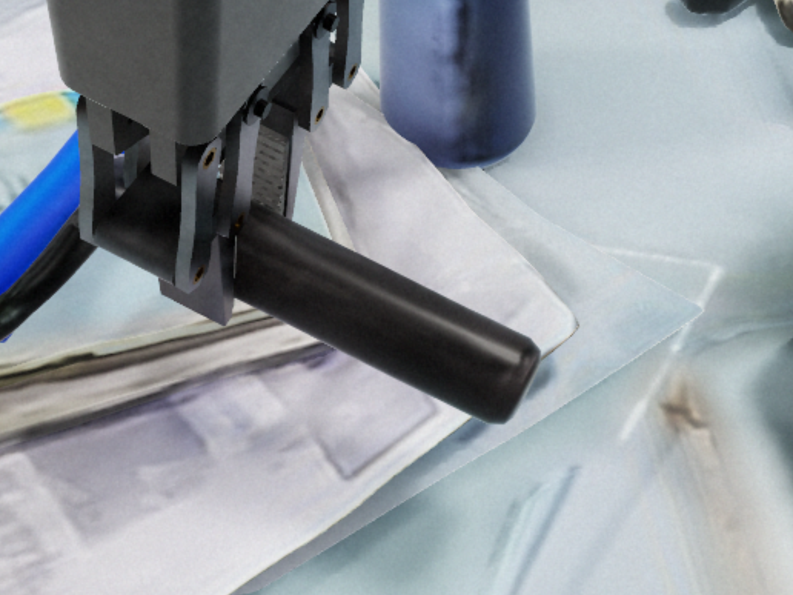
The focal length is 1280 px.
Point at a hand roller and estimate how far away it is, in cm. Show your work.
Pixel: (494, 375)
Edge pixels: (358, 359), (400, 273)
Size in the image = sqrt((400 - 358)^2 + (359 - 273)^2) = 96 px
True size: about 2.9 cm
Distance = focal length * true size / size in the image = 1280 * 2.9 / 96 = 38.7 cm
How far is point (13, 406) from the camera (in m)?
0.446
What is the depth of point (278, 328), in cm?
46.1
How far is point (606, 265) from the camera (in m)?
0.487
